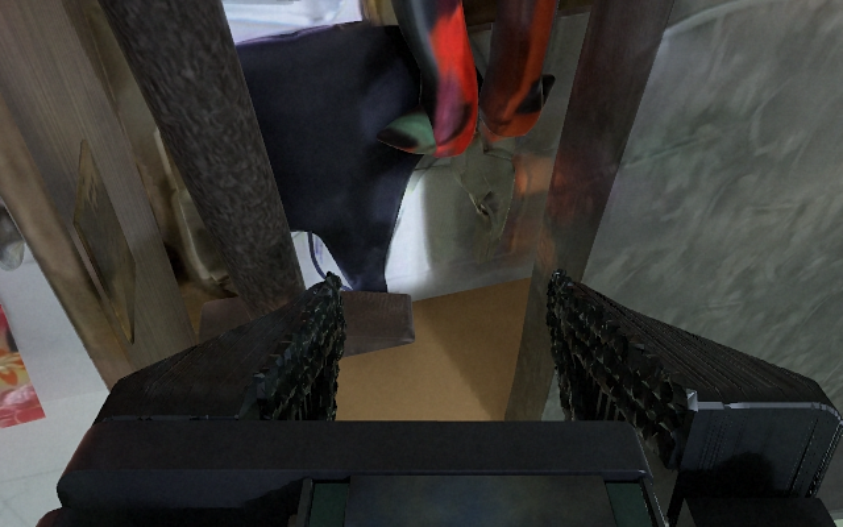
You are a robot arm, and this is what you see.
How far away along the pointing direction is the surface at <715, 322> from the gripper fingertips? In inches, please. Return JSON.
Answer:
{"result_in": 2.6}
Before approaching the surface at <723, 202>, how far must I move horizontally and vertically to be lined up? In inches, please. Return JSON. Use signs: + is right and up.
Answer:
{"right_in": 3.2, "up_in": 0.2}
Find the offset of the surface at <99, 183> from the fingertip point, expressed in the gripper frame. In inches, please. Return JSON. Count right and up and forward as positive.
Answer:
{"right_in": -4.0, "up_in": 0.4, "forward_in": 1.8}
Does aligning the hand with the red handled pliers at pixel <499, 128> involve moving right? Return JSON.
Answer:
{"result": true}
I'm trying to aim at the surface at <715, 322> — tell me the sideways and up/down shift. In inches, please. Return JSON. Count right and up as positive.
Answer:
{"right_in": 4.0, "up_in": -2.1}
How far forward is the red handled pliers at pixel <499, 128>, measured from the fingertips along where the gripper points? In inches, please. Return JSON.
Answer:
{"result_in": 4.7}
